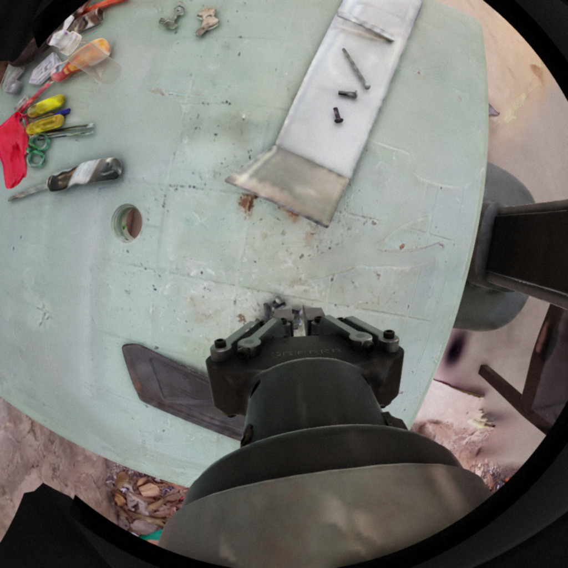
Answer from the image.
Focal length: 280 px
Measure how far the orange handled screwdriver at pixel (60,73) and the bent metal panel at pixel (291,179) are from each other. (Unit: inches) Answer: 14.7 in
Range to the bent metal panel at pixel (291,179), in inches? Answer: 9.0 in
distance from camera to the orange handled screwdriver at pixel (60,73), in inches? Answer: 8.5 in
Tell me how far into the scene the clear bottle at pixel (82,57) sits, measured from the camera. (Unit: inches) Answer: 6.8 in
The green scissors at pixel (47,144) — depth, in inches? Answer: 10.0 in
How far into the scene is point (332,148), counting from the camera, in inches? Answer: 10.1 in
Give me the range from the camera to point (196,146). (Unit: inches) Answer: 10.4 in
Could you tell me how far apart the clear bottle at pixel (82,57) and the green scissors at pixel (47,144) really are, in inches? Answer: 5.7 in
